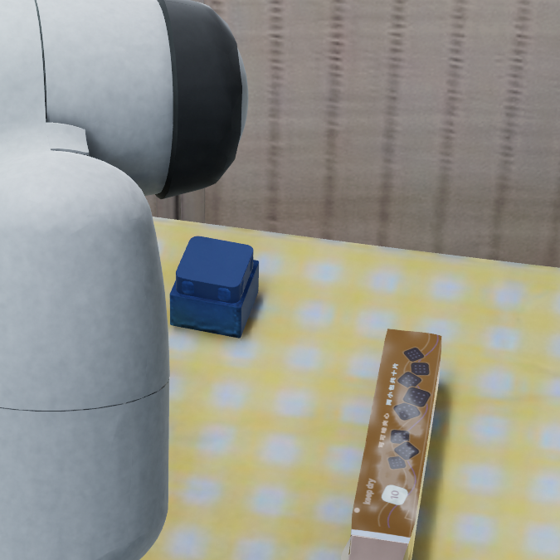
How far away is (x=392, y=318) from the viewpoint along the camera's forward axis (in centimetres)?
174.3

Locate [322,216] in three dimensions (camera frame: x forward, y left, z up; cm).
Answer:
(227.1, -4.9, 7.3)

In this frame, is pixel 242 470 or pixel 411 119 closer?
pixel 242 470

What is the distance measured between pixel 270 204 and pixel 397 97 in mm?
203

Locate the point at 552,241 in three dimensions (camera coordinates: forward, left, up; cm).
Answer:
(231.0, -32.0, 4.6)

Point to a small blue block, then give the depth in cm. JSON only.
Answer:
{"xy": [224, 301], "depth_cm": 169.8}

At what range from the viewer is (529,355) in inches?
67.41

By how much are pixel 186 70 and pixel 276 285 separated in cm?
81.8

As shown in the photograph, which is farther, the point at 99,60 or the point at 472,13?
the point at 472,13

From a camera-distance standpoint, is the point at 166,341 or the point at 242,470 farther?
the point at 242,470

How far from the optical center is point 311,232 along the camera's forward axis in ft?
7.50

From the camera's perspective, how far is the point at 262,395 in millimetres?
1668

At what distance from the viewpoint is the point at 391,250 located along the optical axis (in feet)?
5.94

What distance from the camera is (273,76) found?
7.013 ft

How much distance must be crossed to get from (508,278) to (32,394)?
95.2 centimetres

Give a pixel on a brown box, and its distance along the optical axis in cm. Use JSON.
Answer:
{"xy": [382, 558], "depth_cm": 153.5}

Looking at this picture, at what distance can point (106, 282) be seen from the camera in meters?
0.89

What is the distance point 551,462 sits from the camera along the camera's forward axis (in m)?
1.62

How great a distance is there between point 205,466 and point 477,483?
22.2 centimetres
